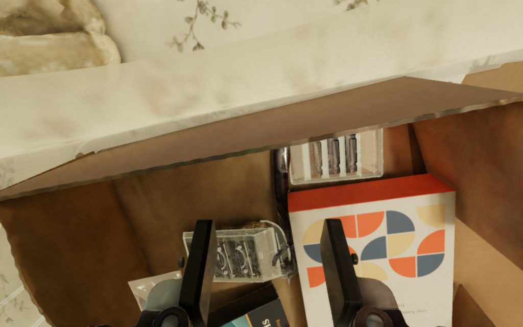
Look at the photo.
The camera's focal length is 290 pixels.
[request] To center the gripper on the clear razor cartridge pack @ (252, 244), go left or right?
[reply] left
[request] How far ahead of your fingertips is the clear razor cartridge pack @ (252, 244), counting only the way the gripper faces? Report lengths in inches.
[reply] 2.2
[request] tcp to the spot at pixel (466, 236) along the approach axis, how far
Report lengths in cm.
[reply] 6.2
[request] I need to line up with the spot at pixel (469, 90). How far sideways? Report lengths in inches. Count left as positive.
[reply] -3.8
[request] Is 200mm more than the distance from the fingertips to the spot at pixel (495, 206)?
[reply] Yep.
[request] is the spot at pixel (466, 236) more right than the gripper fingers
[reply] Yep.
